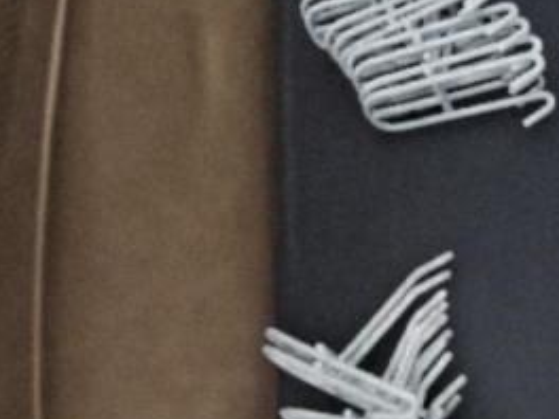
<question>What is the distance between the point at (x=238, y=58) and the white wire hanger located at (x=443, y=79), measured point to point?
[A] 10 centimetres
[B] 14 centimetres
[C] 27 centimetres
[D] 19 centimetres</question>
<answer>A</answer>
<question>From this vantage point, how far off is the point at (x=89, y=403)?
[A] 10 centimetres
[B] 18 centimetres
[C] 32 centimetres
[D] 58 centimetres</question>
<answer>B</answer>
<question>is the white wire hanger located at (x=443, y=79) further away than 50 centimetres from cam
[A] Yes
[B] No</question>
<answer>B</answer>
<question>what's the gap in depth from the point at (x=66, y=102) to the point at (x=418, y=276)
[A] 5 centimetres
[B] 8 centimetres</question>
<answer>A</answer>
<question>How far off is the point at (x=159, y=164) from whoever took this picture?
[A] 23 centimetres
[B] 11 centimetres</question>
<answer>A</answer>
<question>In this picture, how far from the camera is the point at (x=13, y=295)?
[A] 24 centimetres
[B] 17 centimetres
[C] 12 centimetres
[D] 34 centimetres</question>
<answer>B</answer>
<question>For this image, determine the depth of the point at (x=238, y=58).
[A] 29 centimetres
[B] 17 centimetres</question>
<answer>A</answer>
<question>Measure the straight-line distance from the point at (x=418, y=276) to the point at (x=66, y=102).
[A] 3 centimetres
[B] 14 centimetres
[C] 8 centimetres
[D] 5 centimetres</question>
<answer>B</answer>
